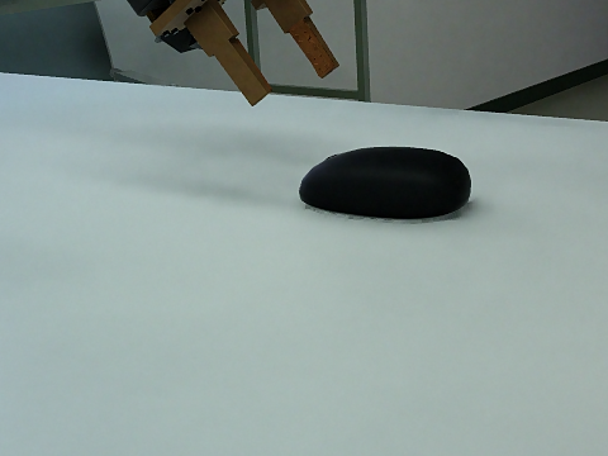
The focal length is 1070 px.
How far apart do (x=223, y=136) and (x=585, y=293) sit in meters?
0.410

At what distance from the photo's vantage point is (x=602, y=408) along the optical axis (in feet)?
1.186

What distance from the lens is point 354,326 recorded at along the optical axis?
44.2 cm

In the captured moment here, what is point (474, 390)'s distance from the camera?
37.9 cm

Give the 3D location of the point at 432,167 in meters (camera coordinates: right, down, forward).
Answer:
(0.069, -0.032, 0.573)

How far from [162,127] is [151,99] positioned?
5.42 inches

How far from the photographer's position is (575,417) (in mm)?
356

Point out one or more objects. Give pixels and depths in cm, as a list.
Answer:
- black computer mouse (431, 185): 56.8 cm

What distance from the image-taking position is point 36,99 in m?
1.036

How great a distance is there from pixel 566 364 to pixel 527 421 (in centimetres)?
4.8

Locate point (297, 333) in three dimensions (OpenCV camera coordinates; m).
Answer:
(-0.003, 0.043, 0.438)

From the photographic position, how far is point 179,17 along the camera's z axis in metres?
0.569

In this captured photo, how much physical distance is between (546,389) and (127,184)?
0.383 meters

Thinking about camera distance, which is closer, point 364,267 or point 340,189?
point 364,267

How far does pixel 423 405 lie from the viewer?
1.215 feet

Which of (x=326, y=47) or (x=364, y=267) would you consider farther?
(x=326, y=47)

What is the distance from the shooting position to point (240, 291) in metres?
0.488

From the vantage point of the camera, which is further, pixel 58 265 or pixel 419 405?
pixel 58 265
